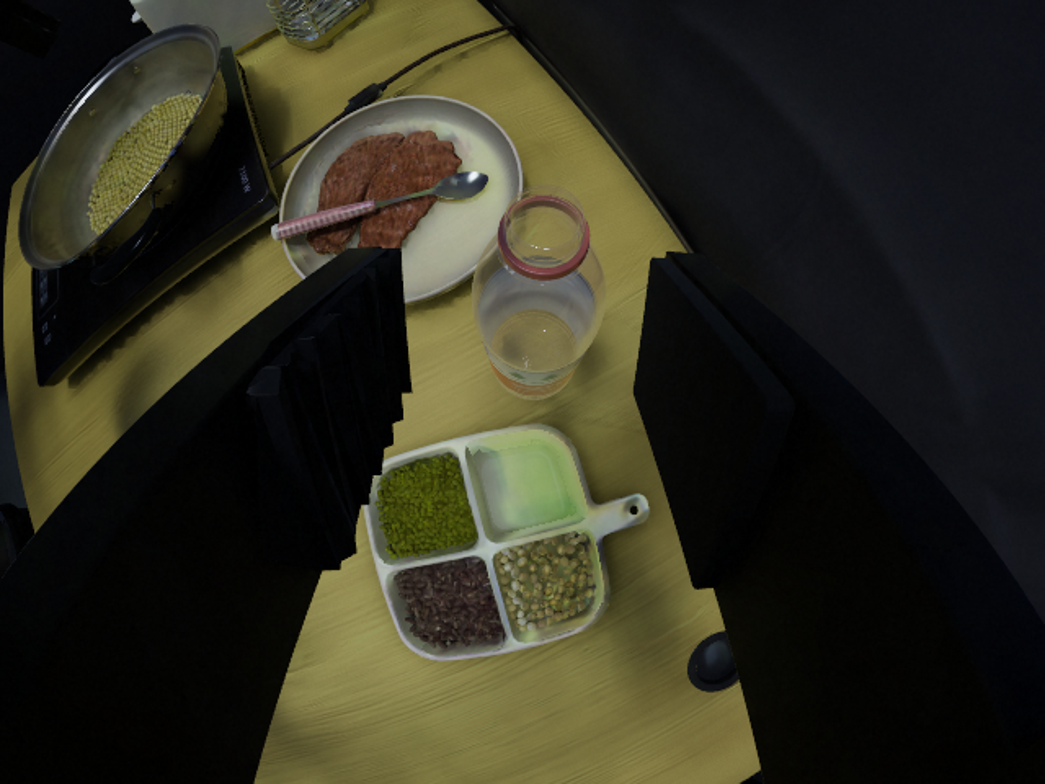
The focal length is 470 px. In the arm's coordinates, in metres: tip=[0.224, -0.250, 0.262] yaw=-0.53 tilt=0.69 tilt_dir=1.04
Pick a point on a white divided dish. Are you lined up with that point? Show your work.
White divided dish: at (508, 477)
Where the gripper would land, going straight down: (524, 425)
Gap right in the image: about -0.011 m
Gap up in the image: about -0.039 m
Image right, in the arm's axes = (cos(yaw), sin(yaw)) = (cos(-0.53), sin(-0.53)) = (0.863, -0.506)
Image up, in the arm's axes = (-sin(yaw), cos(yaw)) = (0.506, 0.863)
Move = gap right * image right + gap up * image up = -0.011 * (0.863, -0.506) + (-0.039) * (0.506, 0.863) = (-0.029, -0.028) m
New position = tip + move = (0.224, -0.250) + (-0.029, -0.028) = (0.195, -0.278) m
Distance to move = sqrt((-0.029)^2 + (-0.028)^2) = 0.040 m
Lined up (within 0.02 m)? 0.040 >= 0.02, so no
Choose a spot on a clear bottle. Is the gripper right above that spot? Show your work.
Clear bottle: at (547, 340)
Where the gripper would land, going straight down: (524, 425)
Gap right in the image: about 0.010 m
Gap up in the image: about 0.024 m
Image right, in the arm's axes = (cos(yaw), sin(yaw)) = (cos(-0.53), sin(-0.53)) = (0.863, -0.506)
Image up, in the arm's axes = (-sin(yaw), cos(yaw)) = (0.506, 0.863)
Move = gap right * image right + gap up * image up = 0.010 * (0.863, -0.506) + 0.024 * (0.506, 0.863) = (0.021, 0.016) m
New position = tip + move = (0.224, -0.250) + (0.021, 0.016) = (0.245, -0.234) m
Distance to move = sqrt(0.021^2 + 0.016^2) = 0.026 m
Lined up (within 0.02 m)? 0.026 >= 0.02, so no
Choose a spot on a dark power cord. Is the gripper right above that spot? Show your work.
Dark power cord: at (361, 98)
Where the gripper would land, going straight down: (524, 425)
Gap right in the image: about -0.160 m
Gap up in the image: about 0.299 m
Image right, in the arm's axes = (cos(yaw), sin(yaw)) = (cos(-0.53), sin(-0.53)) = (0.863, -0.506)
Image up, in the arm's axes = (-sin(yaw), cos(yaw)) = (0.506, 0.863)
Move = gap right * image right + gap up * image up = -0.160 * (0.863, -0.506) + 0.299 * (0.506, 0.863) = (0.013, 0.339) m
New position = tip + move = (0.224, -0.250) + (0.013, 0.339) = (0.237, 0.089) m
Distance to move = sqrt(0.013^2 + 0.339^2) = 0.339 m
Lined up (within 0.02 m)? 0.339 >= 0.02, so no
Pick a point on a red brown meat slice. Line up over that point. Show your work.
Red brown meat slice: at (418, 160)
Where the gripper would land, going straight down: (524, 425)
Gap right in the image: about -0.097 m
Gap up in the image: about 0.226 m
Image right, in the arm's axes = (cos(yaw), sin(yaw)) = (cos(-0.53), sin(-0.53)) = (0.863, -0.506)
Image up, in the arm's axes = (-sin(yaw), cos(yaw)) = (0.506, 0.863)
Move = gap right * image right + gap up * image up = -0.097 * (0.863, -0.506) + 0.226 * (0.506, 0.863) = (0.031, 0.244) m
New position = tip + move = (0.224, -0.250) + (0.031, 0.244) = (0.255, -0.006) m
Distance to move = sqrt(0.031^2 + 0.244^2) = 0.246 m
Lined up before moving (within 0.02 m)? 0.246 >= 0.02, so no
